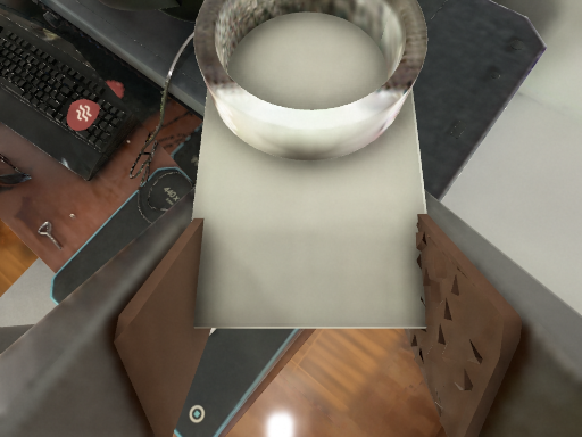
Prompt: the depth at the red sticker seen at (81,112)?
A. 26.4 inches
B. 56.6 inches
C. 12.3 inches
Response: A

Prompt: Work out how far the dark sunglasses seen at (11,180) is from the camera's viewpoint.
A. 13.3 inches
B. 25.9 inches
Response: B

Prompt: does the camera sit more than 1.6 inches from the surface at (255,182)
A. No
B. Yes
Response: B

